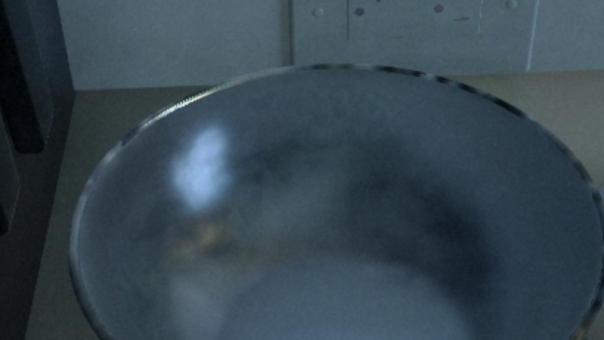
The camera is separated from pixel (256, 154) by 0.484 m.
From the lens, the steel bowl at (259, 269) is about 0.477 m away.
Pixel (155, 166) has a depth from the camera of 0.455 m.
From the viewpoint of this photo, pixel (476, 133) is 0.464 m away.
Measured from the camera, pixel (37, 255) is 0.483 m away.
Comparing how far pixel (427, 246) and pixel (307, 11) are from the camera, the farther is pixel (307, 11).
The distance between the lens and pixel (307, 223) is 0.489 m.
